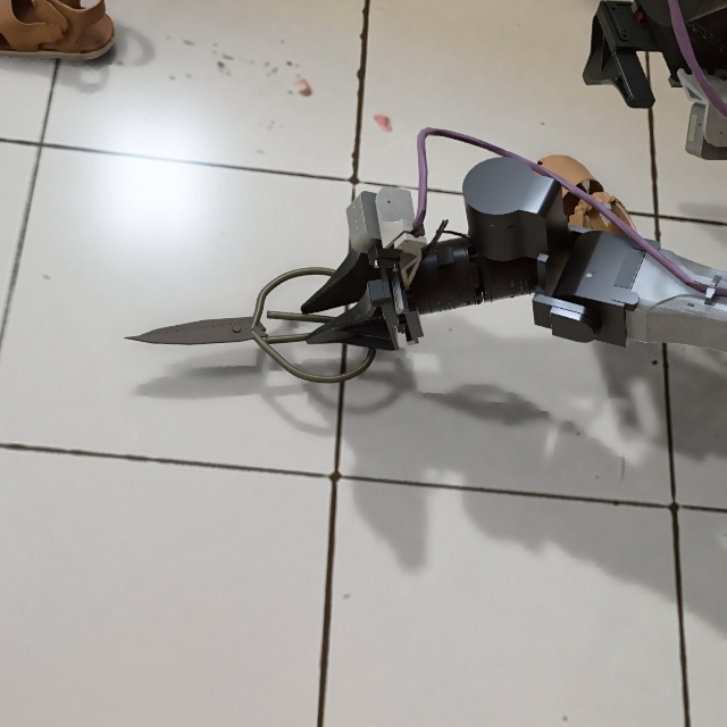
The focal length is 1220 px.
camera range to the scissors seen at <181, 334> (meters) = 1.040
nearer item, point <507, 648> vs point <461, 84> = point <507, 648>
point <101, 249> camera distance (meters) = 1.113
